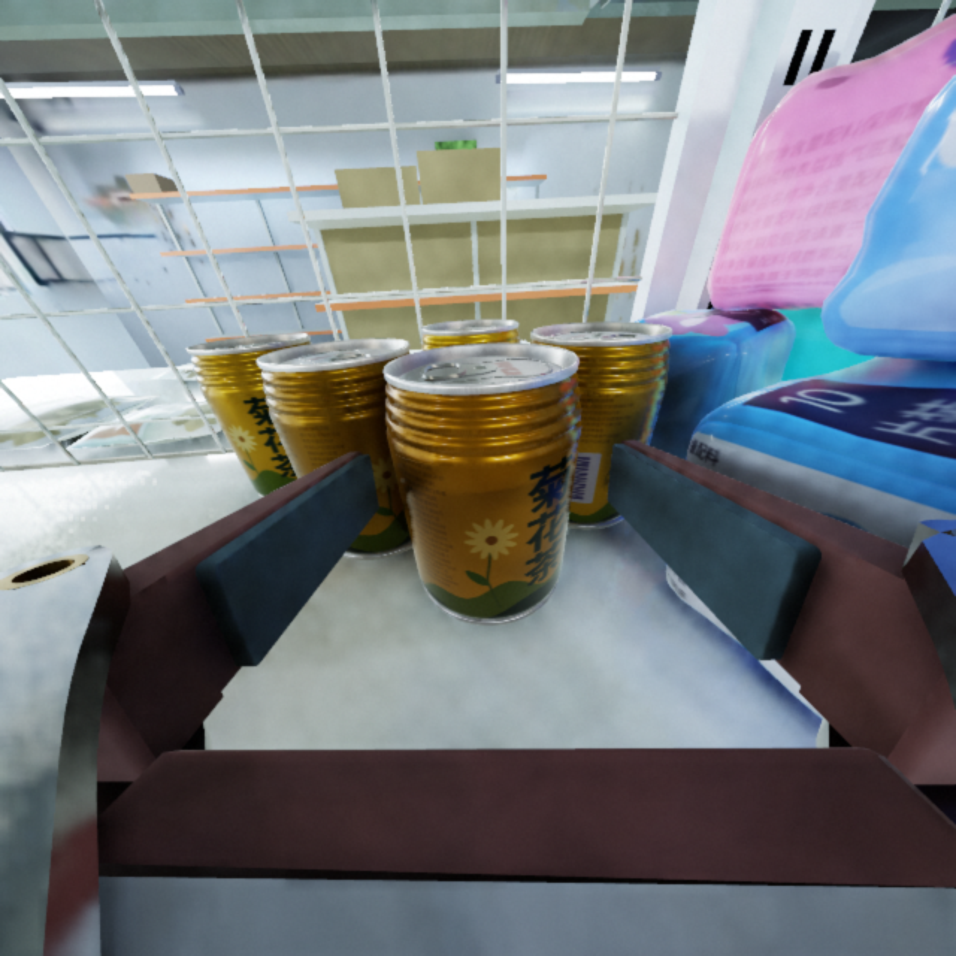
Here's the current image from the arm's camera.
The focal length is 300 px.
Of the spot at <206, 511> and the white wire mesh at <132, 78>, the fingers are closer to the spot at <206, 511>.
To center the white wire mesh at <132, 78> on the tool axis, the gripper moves 18 cm to the left and 17 cm up.
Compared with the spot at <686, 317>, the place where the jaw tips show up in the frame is lower.
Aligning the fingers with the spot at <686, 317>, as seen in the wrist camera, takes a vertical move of 6 cm up.
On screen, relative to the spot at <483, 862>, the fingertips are higher.
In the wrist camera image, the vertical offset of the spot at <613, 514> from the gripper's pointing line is 3 cm down.
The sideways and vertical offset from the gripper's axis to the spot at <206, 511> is 17 cm to the left and 5 cm down.
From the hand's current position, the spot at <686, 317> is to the right.
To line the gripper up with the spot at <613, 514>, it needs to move 6 cm to the right.
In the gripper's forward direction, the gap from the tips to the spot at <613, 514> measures 3 cm.
